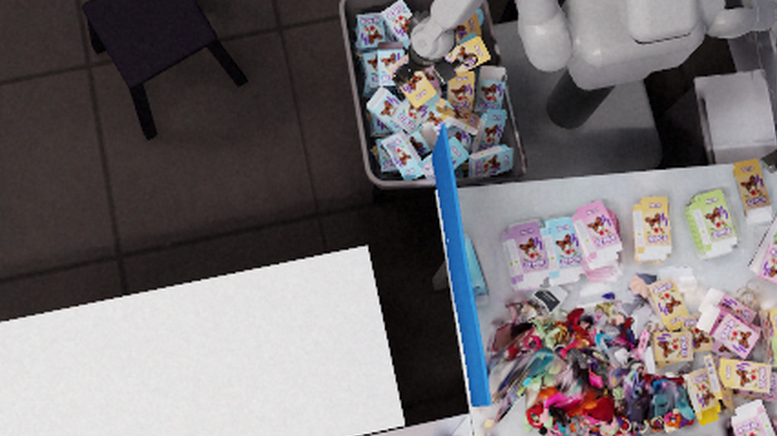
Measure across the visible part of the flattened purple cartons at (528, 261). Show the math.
True size ≈ 15.1 cm
Edges: (520, 224), (535, 286)
Size in the image = √((535 − 520)² + (286 − 224)²) = 64 px
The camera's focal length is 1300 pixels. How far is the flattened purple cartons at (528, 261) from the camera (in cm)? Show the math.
Distance from the camera = focal length × true size / size in the image = 1300 × 15.1 / 64 = 306.7 cm
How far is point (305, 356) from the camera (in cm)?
307.5
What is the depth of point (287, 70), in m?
4.02
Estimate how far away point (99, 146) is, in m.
3.94
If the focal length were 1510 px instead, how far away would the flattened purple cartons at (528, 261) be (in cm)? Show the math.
Distance from the camera = focal length × true size / size in the image = 1510 × 15.1 / 64 = 356.3 cm
